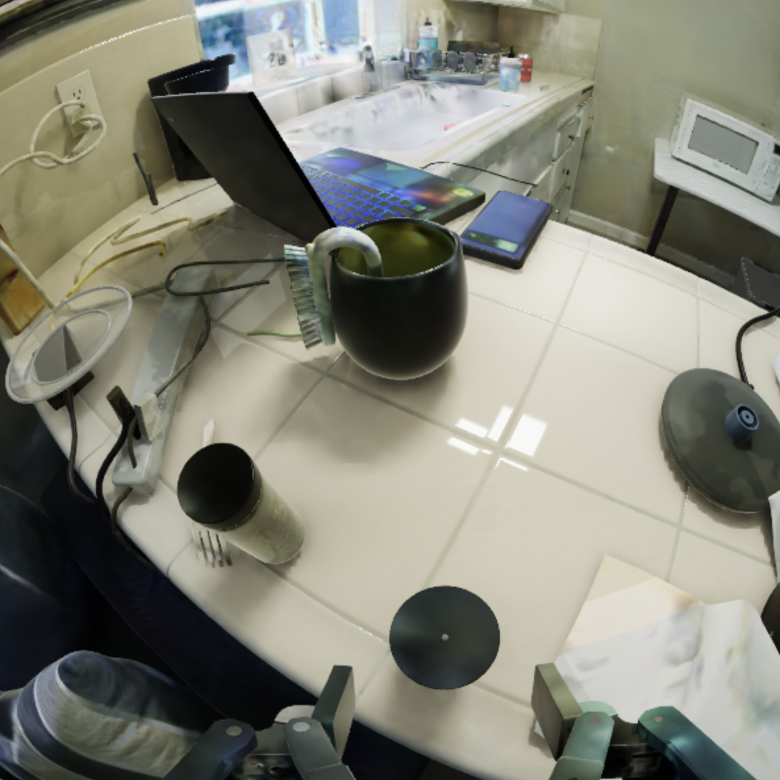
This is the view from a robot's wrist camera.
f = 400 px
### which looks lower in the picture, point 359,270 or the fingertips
the fingertips

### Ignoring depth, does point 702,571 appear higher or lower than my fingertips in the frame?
higher

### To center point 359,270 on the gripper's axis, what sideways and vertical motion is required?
left 2.4 in / up 9.0 in

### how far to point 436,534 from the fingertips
4.8 in

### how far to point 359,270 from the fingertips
11.3 in

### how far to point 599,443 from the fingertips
8.5 in

